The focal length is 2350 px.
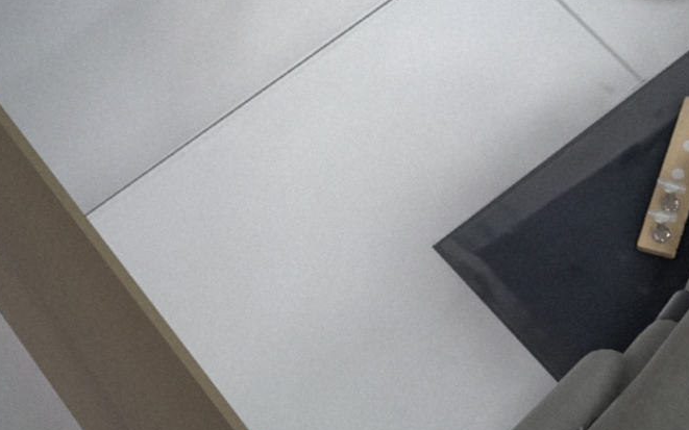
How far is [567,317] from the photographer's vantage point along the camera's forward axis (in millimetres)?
1456

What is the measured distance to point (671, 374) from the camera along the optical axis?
99.8 cm

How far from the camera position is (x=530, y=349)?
1.448m

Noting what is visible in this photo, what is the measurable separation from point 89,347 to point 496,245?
47.6 cm

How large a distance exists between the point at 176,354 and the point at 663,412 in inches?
10.96

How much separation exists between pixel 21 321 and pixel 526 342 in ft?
1.026

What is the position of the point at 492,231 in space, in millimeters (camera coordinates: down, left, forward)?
(11, -94, 1490)

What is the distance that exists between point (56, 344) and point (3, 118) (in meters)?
0.373

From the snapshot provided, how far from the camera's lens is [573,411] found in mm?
1087

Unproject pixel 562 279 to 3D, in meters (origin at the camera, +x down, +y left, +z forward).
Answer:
(0.040, -0.136, 1.468)

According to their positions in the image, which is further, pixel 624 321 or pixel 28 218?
pixel 624 321

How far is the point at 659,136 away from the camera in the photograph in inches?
59.45

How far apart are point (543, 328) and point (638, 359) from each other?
335 millimetres

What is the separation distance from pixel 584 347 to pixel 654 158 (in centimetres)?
14.1

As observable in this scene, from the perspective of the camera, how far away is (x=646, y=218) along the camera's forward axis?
4.831 feet

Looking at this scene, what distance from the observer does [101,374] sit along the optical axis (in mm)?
1084

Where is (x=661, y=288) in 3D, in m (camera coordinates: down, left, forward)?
(0.046, -0.197, 1.458)

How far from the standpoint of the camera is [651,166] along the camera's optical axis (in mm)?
1500

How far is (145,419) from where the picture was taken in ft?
3.372

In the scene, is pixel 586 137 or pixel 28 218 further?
pixel 586 137
